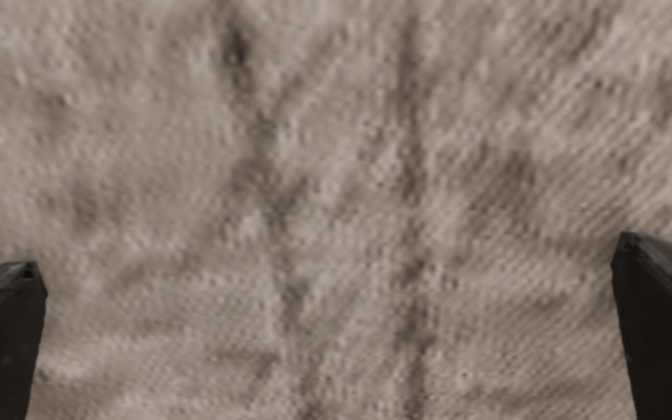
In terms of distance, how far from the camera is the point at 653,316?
75mm

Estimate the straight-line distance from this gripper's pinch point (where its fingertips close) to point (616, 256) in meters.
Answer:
0.03

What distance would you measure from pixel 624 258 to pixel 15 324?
0.07 metres

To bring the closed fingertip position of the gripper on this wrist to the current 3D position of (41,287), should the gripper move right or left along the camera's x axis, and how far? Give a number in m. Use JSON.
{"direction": "left", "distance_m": 0.033}

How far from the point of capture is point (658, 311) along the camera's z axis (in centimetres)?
7.3

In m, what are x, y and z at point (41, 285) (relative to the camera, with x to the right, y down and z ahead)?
(-0.035, 0.009, 0.089)

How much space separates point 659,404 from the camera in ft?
0.24

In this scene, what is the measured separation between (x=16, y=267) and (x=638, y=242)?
6.9 centimetres

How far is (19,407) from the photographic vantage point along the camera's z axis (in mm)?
81

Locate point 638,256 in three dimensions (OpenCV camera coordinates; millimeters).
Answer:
(32, 5, 80)

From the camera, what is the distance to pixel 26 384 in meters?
0.08

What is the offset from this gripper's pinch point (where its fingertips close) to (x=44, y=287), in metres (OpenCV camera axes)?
(-0.033, 0.002, 0.001)

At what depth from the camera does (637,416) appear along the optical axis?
78mm

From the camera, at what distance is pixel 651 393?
75 millimetres

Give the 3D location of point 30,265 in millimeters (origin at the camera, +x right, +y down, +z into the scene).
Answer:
(-35, 6, 87)

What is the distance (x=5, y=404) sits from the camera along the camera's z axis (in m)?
0.08

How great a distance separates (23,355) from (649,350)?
66 mm

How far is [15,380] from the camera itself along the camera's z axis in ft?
0.26
